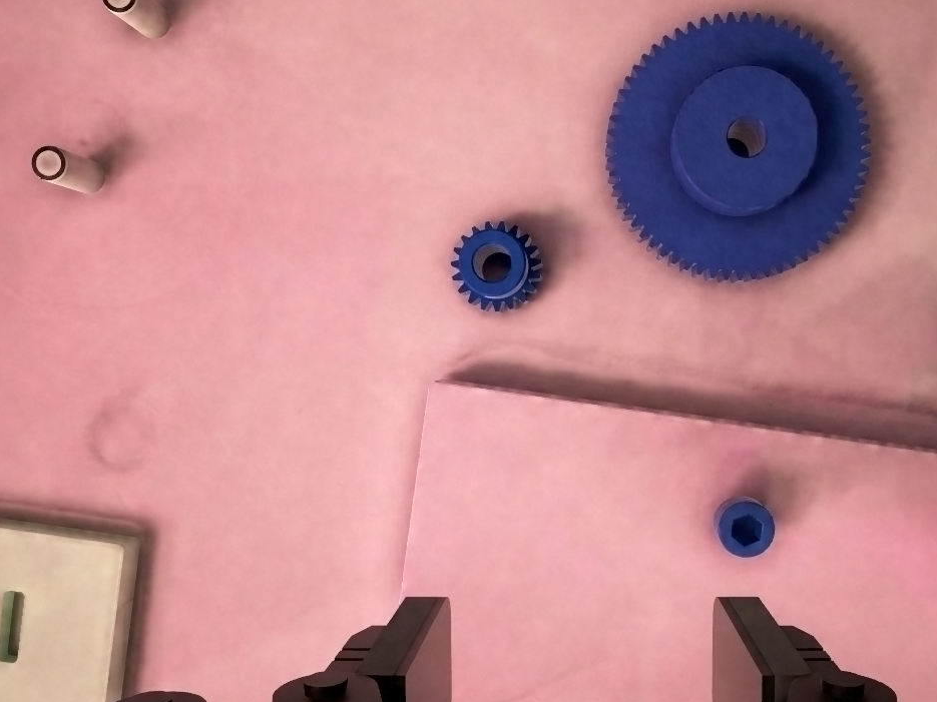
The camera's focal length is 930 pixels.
[request] up or down in the cam view to aim at the blue disc at x=673, y=166
[reply] up
[request] right shift needed to reach the blue disc at x=673, y=166? True or false?
[reply] true
[request] Should the hand be moved left or right to match up with the small blue fastener at x=745, y=528?
[reply] right
[request] How far does the hand have to reach forward to get level with the blue disc at x=673, y=166?
[reply] 7.0 centimeters
[request] To aim at the spot at x=284, y=483, where should the TCP go, across and up or down?
[reply] left 7.2 centimeters; up 1.6 centimeters
[request] Is the gap between the fingertips and the spot at x=298, y=604 smaller than 6 centimeters? True or false?
[reply] false
[request] By how much should the gripper move forward to bring its tips level with the spot at x=284, y=483?
[reply] 7.9 centimeters
[request] Still short of the small blue fastener at x=745, y=528 after the jaws advance 3 centimeters straight ahead? True or false?
[reply] true
